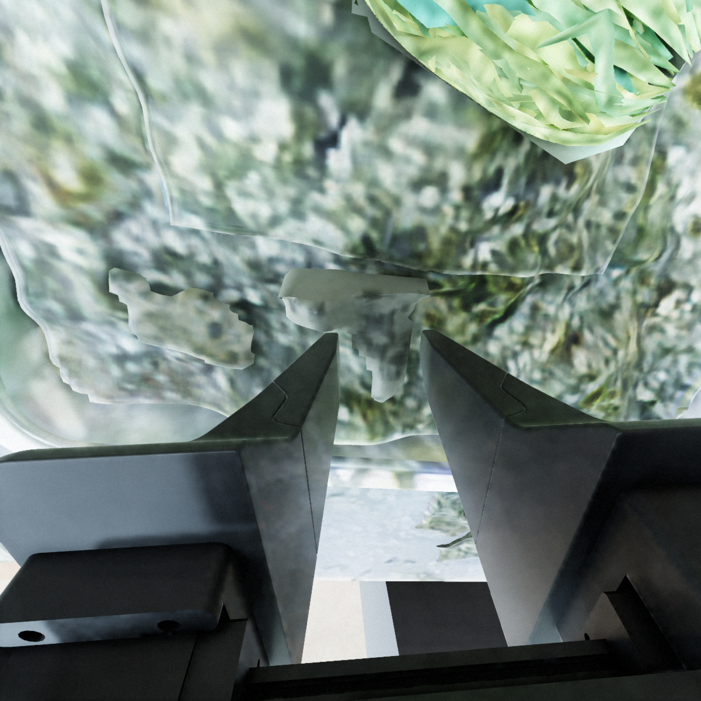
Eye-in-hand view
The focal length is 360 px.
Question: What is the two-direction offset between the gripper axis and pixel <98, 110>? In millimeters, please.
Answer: Translate 68 millimeters left and 64 millimeters up.

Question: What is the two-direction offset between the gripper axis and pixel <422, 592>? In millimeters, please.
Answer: Translate 53 millimeters right and 349 millimeters down.

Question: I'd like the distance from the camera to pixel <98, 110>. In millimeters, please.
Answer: Somewhere near 88 millimeters.

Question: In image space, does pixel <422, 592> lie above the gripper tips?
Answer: No.

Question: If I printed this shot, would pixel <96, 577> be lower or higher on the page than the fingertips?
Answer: Pixel <96, 577> is lower in the shot.

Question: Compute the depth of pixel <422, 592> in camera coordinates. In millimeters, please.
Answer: About 363 millimeters.

